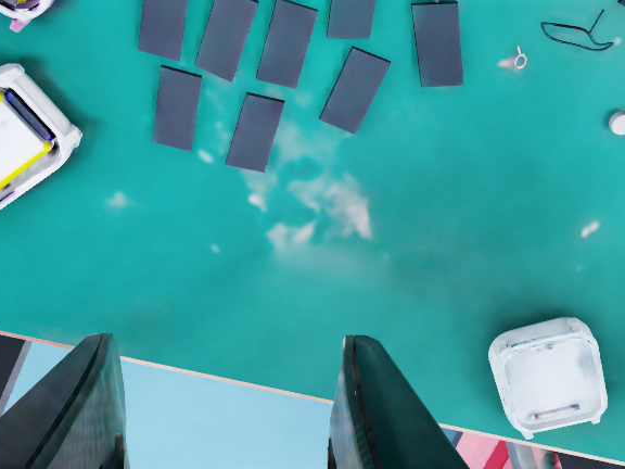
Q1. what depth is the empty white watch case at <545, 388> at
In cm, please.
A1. Around 30.6 cm

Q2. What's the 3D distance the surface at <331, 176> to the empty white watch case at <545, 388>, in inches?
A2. Around 4.5 in

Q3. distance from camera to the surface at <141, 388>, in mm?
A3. Around 1314 mm

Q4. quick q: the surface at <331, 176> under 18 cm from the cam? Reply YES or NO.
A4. NO

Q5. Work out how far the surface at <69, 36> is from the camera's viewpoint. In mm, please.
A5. Around 246 mm

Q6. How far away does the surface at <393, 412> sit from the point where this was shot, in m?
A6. Around 0.082 m

